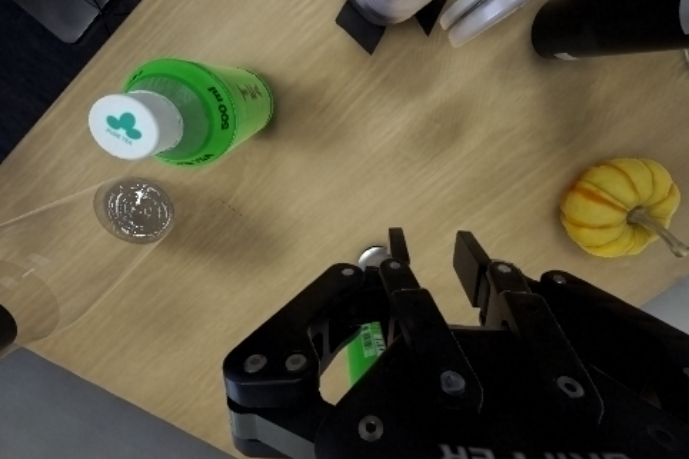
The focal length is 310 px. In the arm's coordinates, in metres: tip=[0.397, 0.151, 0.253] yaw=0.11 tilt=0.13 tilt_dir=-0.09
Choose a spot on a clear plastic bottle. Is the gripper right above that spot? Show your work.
Clear plastic bottle: pixel (105, 218)
Going straight down, the gripper lands at: (373, 156)
Gap right in the picture ~ -0.242 m
Gap up in the picture ~ -0.031 m
Picture right, in the arm's axes = (cos(yaw), sin(yaw)) = (cos(0.11), sin(0.11)) = (0.994, 0.110)
Picture up, in the arm's axes = (-sin(yaw), cos(yaw)) = (-0.110, 0.994)
Move = gap right * picture right + gap up * picture up = -0.242 * (0.994, 0.110) + (-0.031) * (-0.110, 0.994) = (-0.237, -0.057) m
Goal = tip + move = (0.397, 0.151) + (-0.237, -0.057) = (0.160, 0.094) m
Distance to move = sqrt((-0.237)**2 + (-0.057)**2) = 0.244 m
Lined up (within 0.02 m)? 0.244 >= 0.02, so no
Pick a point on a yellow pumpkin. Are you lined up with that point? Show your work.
Yellow pumpkin: pixel (605, 198)
Going straight down, the gripper lands at: (373, 156)
Gap right in the picture ~ 0.263 m
Gap up in the picture ~ -0.035 m
Picture right, in the arm's axes = (cos(yaw), sin(yaw)) = (cos(0.11), sin(0.11)) = (0.994, 0.110)
Picture up, in the arm's axes = (-sin(yaw), cos(yaw)) = (-0.110, 0.994)
Move = gap right * picture right + gap up * picture up = 0.263 * (0.994, 0.110) + (-0.035) * (-0.110, 0.994) = (0.265, -0.006) m
Goal = tip + move = (0.397, 0.151) + (0.265, -0.006) = (0.662, 0.145) m
Distance to move = sqrt(0.265**2 + (-0.006)**2) = 0.265 m
Lined up (within 0.02 m)? 0.265 >= 0.02, so no
